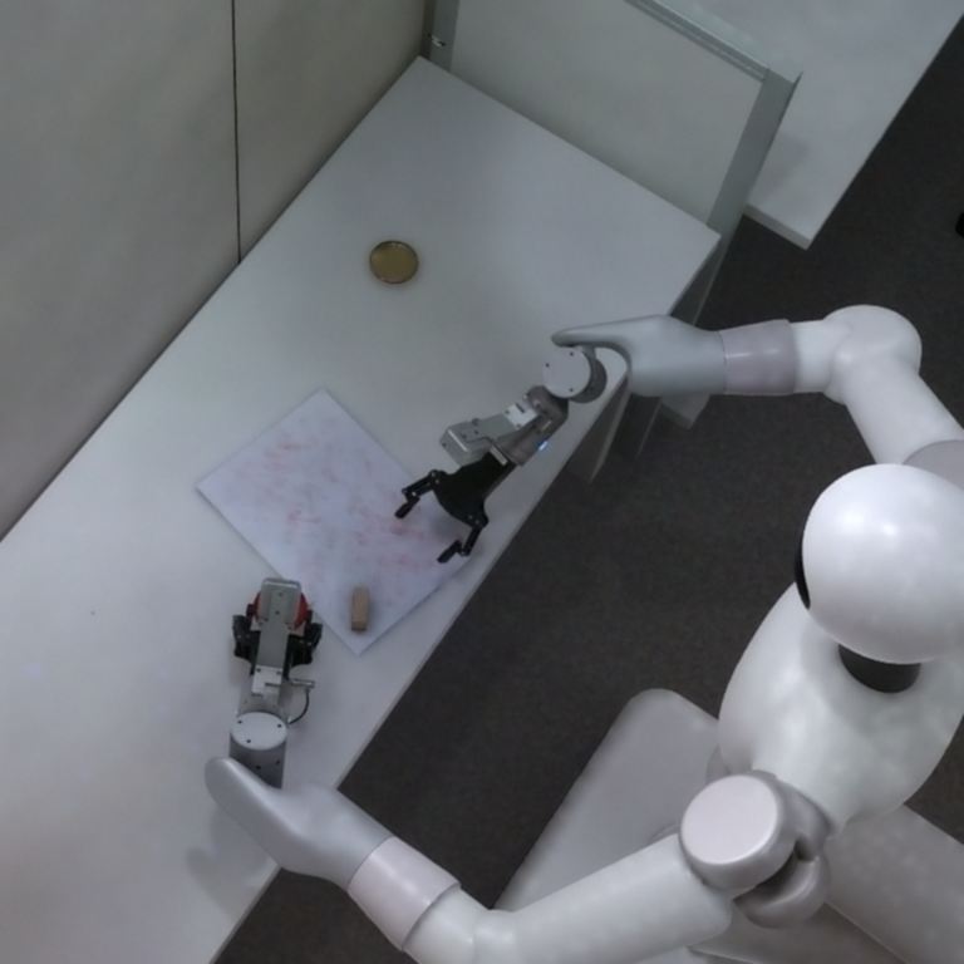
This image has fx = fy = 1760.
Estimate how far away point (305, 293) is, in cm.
232.3
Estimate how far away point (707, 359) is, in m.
2.024
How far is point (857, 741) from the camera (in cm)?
166.7
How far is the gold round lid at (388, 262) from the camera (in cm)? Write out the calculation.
True size ≈ 6.7 cm
Edge pixels: (369, 262), (418, 262)
Size in the image = 418 − 369 = 49 px
Distance from the camera = focal length × true size ÷ size in the image = 1760 × 6.7 ÷ 49 = 240.7 cm
